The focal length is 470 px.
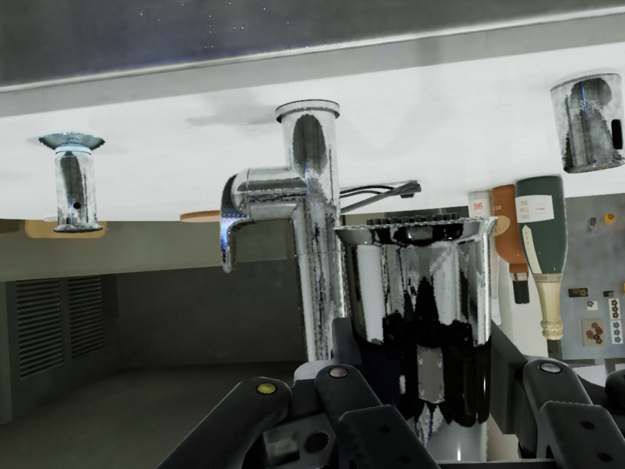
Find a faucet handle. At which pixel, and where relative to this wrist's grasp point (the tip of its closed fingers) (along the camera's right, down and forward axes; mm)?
(231, 209), offset (-96, -57, 200)

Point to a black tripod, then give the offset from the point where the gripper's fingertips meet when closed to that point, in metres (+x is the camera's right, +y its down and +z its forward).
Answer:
[409, 188], offset (0.136, -0.118, 0.661)

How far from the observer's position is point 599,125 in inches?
13.04

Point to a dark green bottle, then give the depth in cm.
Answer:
[535,242], 90.3 cm

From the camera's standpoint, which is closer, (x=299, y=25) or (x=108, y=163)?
(x=299, y=25)

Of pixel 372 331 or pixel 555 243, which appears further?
pixel 555 243

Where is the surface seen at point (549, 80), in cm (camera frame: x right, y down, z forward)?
(17.3, -11.3, 34.7)

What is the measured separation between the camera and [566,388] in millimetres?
109

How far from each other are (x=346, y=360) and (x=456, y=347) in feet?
0.10

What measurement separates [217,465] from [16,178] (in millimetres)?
582

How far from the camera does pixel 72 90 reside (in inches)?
13.09

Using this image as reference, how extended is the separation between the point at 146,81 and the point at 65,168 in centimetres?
12.3

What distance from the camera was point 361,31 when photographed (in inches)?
11.93

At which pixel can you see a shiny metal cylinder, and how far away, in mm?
[73, 197], 391 mm

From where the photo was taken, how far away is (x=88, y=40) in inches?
12.84

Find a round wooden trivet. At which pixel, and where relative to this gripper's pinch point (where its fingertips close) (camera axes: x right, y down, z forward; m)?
[204, 217], offset (-0.285, -0.078, 0.934)

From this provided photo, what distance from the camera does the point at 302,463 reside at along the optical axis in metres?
0.11

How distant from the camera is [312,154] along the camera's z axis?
352 millimetres

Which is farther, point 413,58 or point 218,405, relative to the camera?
point 413,58

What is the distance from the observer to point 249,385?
114 millimetres

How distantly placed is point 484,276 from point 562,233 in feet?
2.86

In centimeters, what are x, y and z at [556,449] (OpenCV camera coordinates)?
(4.5, 3.9, 8.7)
